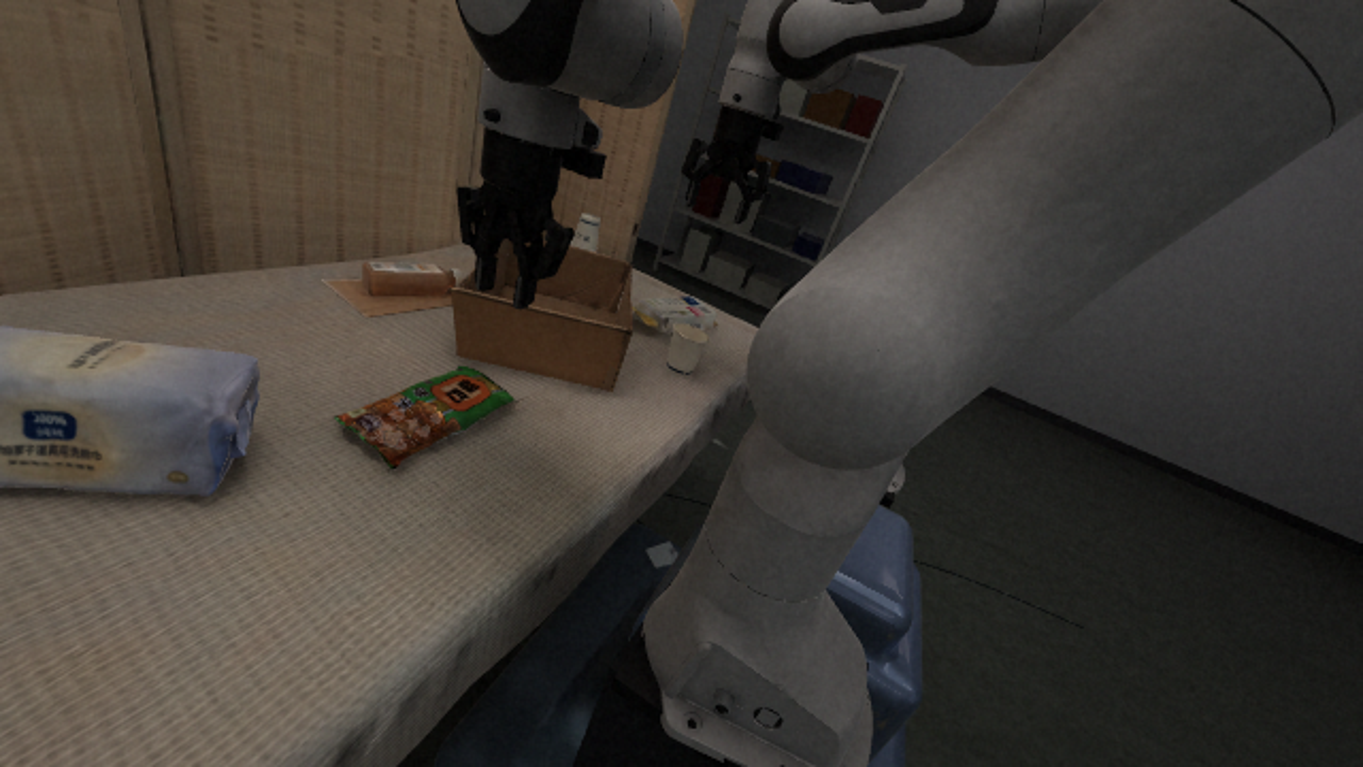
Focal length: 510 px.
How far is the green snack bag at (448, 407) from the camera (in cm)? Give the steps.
True size ~ 18.6 cm
Edge pixels: (364, 442), (500, 387)
Apparent size = sqrt((500 - 364)**2 + (442 - 387)**2) = 147 px
Distance from the camera = focal length * true size / apparent size = 510 * 18.6 / 147 = 64.5 cm
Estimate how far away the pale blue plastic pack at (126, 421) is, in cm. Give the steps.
True size ~ 13.1 cm
Edge pixels: (123, 491), (130, 343)
Apparent size = sqrt((130 - 123)**2 + (491 - 343)**2) = 148 px
Distance from the camera = focal length * true size / apparent size = 510 * 13.1 / 148 = 45.1 cm
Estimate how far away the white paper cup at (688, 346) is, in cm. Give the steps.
True size ~ 10.6 cm
Edge pixels: (682, 379), (692, 326)
Apparent size = sqrt((692 - 682)**2 + (379 - 326)**2) = 54 px
Distance from the camera = focal length * true size / apparent size = 510 * 10.6 / 54 = 100.1 cm
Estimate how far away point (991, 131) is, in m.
0.250
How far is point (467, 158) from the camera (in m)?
1.123
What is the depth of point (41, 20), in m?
0.640
